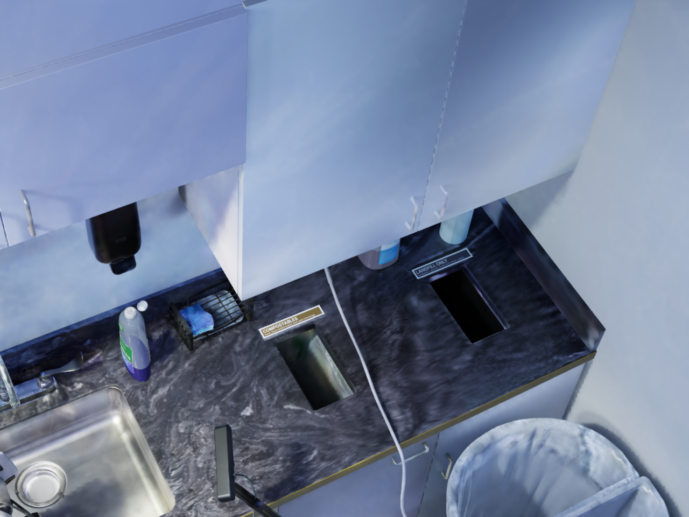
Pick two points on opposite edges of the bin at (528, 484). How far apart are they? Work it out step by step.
True size ≈ 47.9 cm
Edges: (453, 467), (633, 467)
Size in the image = 633 − 453 = 180 px
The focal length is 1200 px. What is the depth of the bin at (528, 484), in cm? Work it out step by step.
Distance from the camera = focal length × true size ÷ size in the image = 1200 × 47.9 ÷ 180 = 319.3 cm
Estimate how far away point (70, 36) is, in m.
1.860
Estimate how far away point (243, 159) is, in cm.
227.1
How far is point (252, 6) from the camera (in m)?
1.987
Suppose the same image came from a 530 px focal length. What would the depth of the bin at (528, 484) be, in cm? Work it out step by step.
Distance from the camera = focal length × true size ÷ size in the image = 530 × 47.9 ÷ 180 = 141.0 cm
